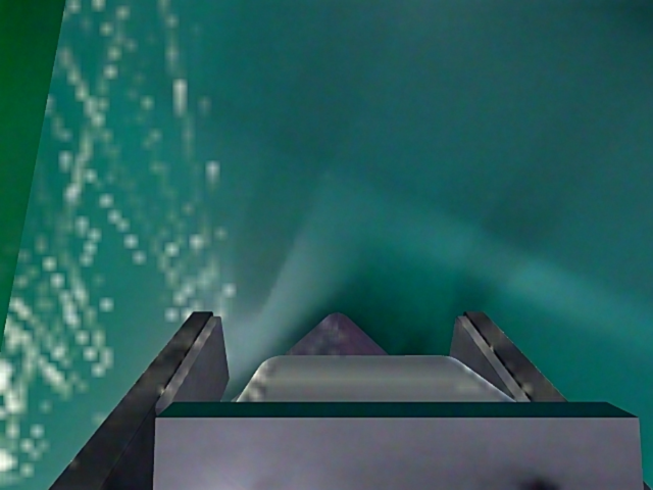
**Question:** camera to the point at (622, 466) distance pls
Use a full sentence.
**Answer:** Looking through the camera, the point at (622, 466) is about 0.7 inches away.

**Question:** The point at (177, 461) — depth? Use a full sentence.
**Answer:** From where the picture was taken, the point at (177, 461) is about 0.7 inches away.

**Question:** What's the 3D distance the point at (170, 352) to the point at (215, 369)? Reply in plain English.
**Answer:** Straight-line distance, the point at (170, 352) to the point at (215, 369): 0.7 inches.

**Question:** please estimate depth for the point at (360, 468)
Use a full sentence.
**Answer:** The depth of the point at (360, 468) is 0.7 inches.

